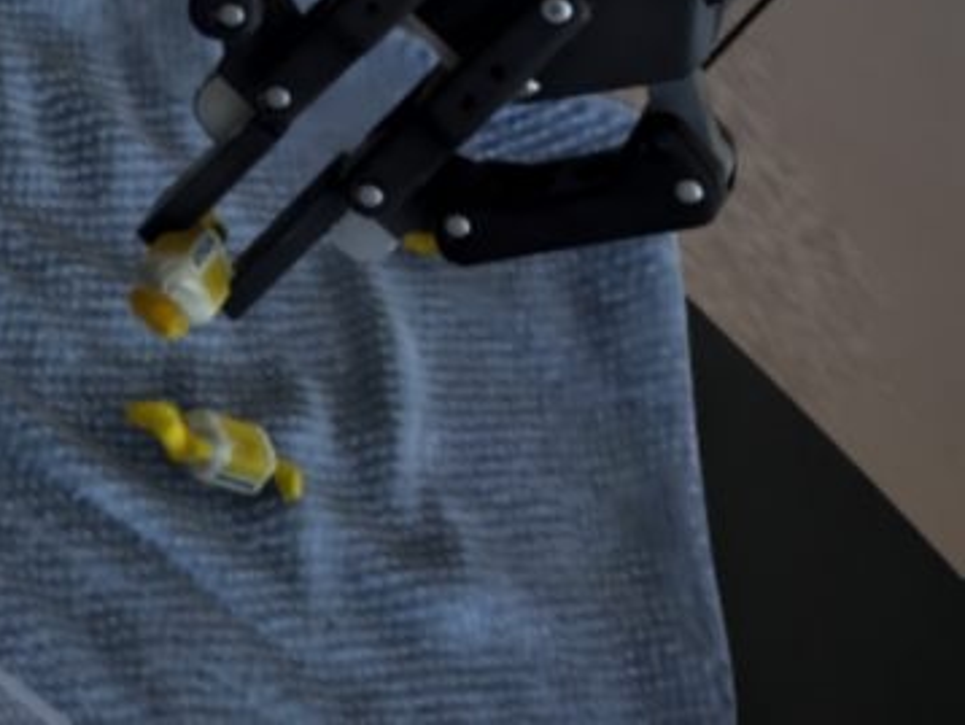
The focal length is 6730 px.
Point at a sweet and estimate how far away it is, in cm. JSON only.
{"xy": [192, 270], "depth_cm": 135.0}
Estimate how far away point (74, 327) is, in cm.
149.8
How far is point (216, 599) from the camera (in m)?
1.460
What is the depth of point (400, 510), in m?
1.541
